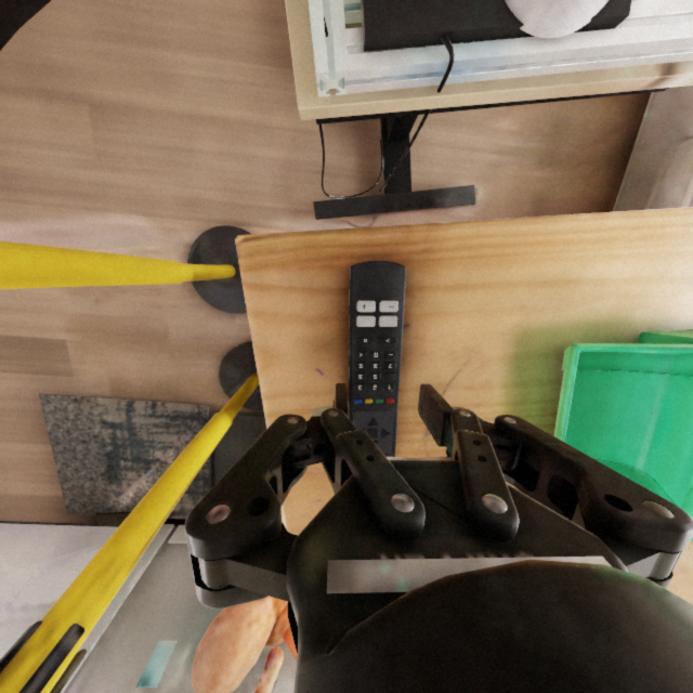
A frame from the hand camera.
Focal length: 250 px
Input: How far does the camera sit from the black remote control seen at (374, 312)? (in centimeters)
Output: Roughly 16.6 cm
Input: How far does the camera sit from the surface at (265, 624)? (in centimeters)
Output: Roughly 68.0 cm
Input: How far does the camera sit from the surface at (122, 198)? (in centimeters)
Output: Roughly 99.3 cm
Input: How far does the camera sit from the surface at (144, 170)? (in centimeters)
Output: Roughly 97.2 cm
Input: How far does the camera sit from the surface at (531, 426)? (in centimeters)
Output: Roughly 11.1 cm
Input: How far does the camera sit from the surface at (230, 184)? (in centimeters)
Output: Roughly 99.5 cm
